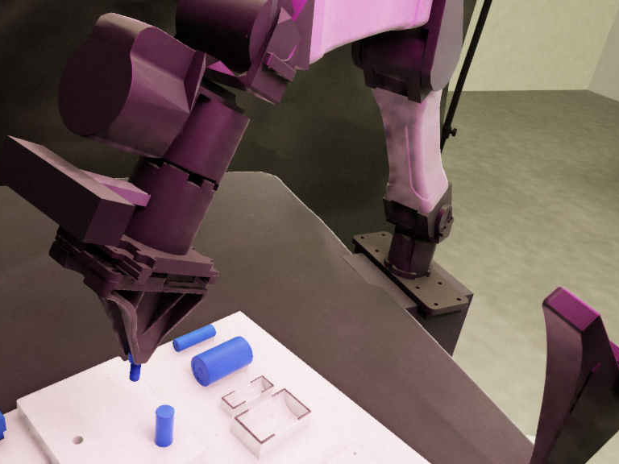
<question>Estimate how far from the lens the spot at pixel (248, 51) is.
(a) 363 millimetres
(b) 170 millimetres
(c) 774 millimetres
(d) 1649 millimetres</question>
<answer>(a)</answer>
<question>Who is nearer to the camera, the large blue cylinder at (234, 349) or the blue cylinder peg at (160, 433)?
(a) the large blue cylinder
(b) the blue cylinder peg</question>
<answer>(b)</answer>
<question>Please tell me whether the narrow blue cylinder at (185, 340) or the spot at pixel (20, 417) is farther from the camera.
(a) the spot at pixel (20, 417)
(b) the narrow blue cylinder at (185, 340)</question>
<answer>(b)</answer>
